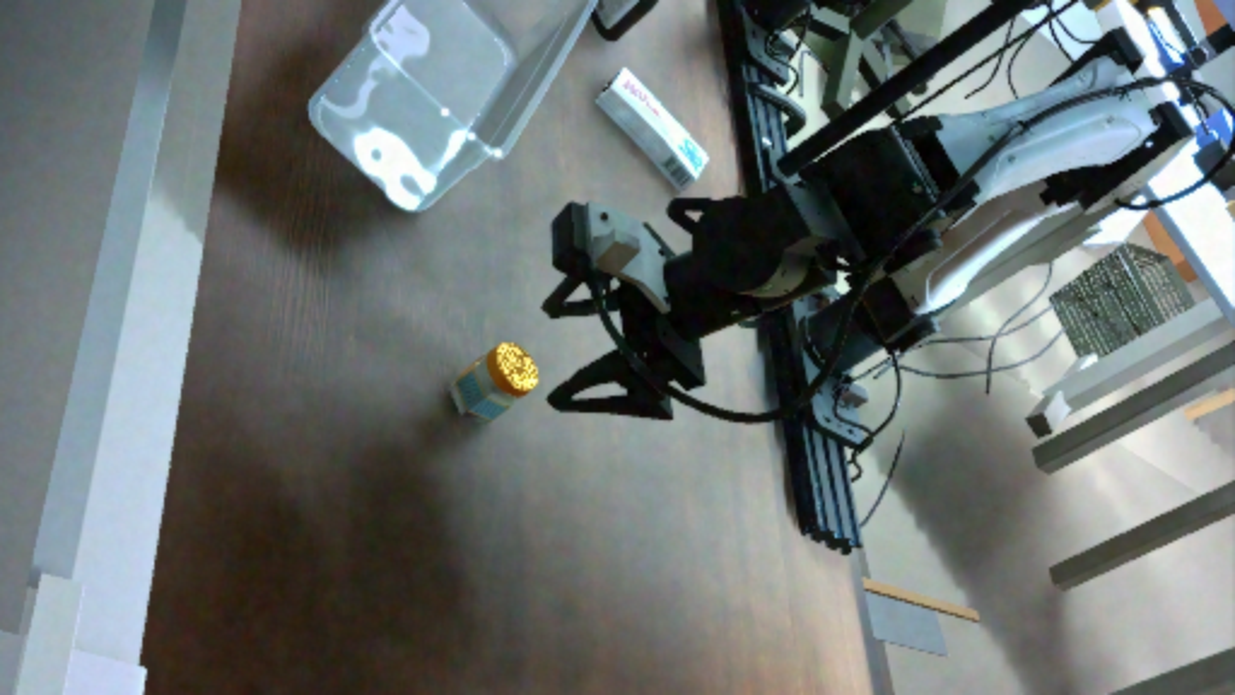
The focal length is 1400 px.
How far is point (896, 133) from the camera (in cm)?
86.3
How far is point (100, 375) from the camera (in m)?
0.319
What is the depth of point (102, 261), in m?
0.337
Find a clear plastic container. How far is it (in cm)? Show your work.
Position in the image: (382, 112)
Edge pixels: (373, 12), (526, 122)
Size in pixels = sqrt((526 - 373)^2 + (122 - 12)^2) = 188 px
True size ≈ 13.8 cm
Depth = focal length * true size / size in pixels = 1400 * 13.8 / 188 = 102.8 cm
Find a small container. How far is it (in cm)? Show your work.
Position in the image: (469, 401)
Edge pixels: (465, 369), (499, 414)
Size in pixels = sqrt((499 - 465)^2 + (414 - 369)^2) = 56 px
True size ≈ 4.0 cm
Depth = focal length * true size / size in pixels = 1400 * 4.0 / 56 = 100.0 cm
